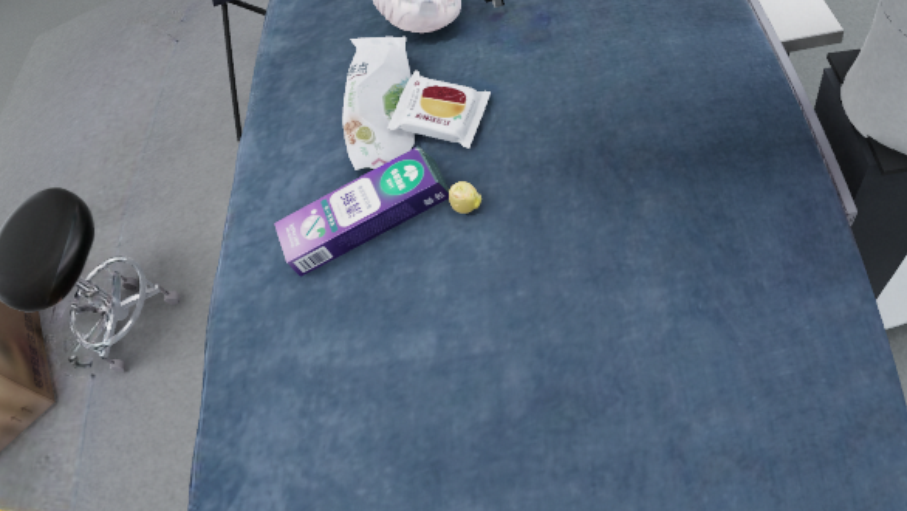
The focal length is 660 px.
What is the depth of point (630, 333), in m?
0.57
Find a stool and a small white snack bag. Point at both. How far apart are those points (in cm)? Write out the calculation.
Stool: at (61, 225), depth ~ 132.1 cm
Small white snack bag: at (429, 113), depth ~ 73.3 cm
Offset across the image ~ 85.0 cm
Depth offset = 132.1 - 73.3 = 58.8 cm
Distance = sqrt(offset across the image**2 + depth offset**2) = sqrt(85.0**2 + 58.8**2) = 103.4 cm
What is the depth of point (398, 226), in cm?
70.0
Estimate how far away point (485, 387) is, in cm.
57.9
